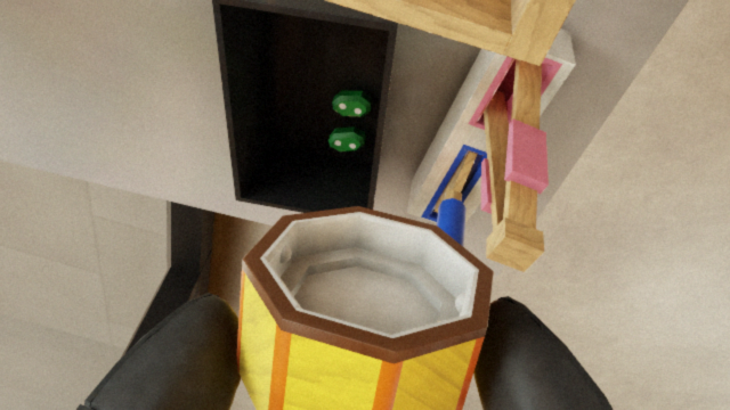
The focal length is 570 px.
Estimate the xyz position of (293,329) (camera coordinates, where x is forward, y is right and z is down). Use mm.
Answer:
(91, -12, 20)

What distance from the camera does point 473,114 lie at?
289mm

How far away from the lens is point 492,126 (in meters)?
0.275

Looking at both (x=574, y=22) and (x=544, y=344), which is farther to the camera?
(x=574, y=22)

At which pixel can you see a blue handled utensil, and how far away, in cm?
(453, 216), 29.9 cm

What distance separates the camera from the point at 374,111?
0.330 metres

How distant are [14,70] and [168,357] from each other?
0.340 meters

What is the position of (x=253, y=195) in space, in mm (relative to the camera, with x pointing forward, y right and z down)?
(336, -66, -6)

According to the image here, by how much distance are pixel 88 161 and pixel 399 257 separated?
0.355 meters

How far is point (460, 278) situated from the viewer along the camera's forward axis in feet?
0.382

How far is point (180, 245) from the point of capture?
1562 millimetres

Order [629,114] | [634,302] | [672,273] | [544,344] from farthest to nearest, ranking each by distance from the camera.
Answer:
[634,302] → [672,273] → [629,114] → [544,344]

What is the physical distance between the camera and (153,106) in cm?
36.5

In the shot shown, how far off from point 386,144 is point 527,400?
0.864 feet

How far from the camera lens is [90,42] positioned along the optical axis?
0.338 meters

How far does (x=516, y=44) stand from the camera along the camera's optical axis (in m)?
0.154

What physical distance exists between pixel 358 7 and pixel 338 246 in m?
0.068

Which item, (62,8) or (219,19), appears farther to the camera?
(62,8)
